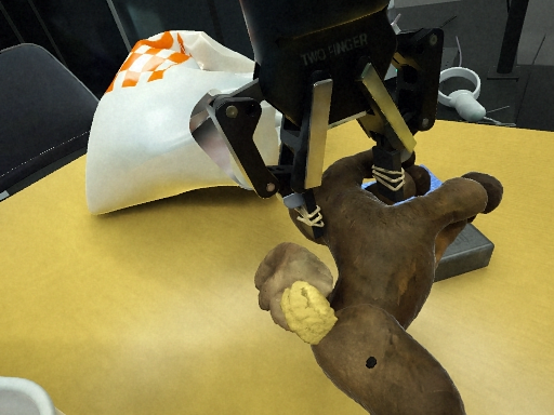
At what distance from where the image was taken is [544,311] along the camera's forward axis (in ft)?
0.93

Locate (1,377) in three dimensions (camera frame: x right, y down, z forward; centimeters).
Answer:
(-11.3, 7.0, 14.0)

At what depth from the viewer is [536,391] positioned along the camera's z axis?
9.44 inches

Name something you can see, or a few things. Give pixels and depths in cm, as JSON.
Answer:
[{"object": "controller", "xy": [476, 110], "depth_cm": 65.1}]

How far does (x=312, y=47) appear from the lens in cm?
17.2

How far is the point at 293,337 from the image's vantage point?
1.004 feet

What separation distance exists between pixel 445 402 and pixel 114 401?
0.920 ft

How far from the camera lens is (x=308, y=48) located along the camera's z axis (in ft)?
0.56

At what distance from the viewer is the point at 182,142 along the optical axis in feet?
1.17

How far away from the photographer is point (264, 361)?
294 mm

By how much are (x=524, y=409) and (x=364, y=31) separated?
26.8cm

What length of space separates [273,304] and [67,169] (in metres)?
0.66

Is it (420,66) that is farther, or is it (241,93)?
(420,66)

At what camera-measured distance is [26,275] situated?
44.5cm

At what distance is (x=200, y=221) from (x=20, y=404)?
0.33 meters

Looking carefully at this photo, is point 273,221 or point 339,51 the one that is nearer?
point 339,51

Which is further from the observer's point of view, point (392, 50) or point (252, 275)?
point (252, 275)

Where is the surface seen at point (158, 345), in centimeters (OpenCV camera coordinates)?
(-11.4, 13.2, 32.6)
